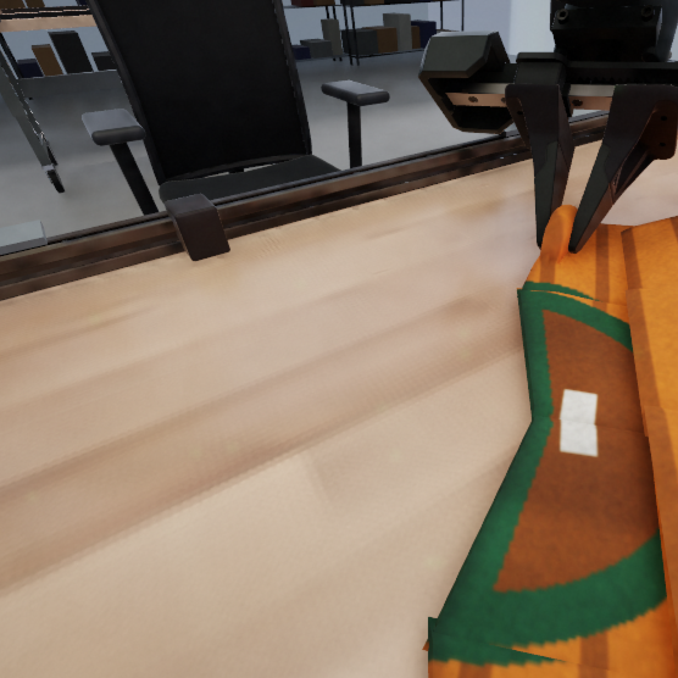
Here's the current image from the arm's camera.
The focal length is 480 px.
Would the spot at (85,299) be more than 20 cm from the camera in this shot? Yes or no?
Yes

farther from camera: the spot at (246,218) or the spot at (560,135)?
The spot at (246,218)

Quick one: depth of the spot at (465,567)? Roughly is fine.
Roughly 12 cm

I'm trying to tell which is farther from the camera, the spot at (556,342) or the spot at (262,200).
The spot at (262,200)

distance from camera to the spot at (77,401)? Roughly is fine.
Roughly 22 cm

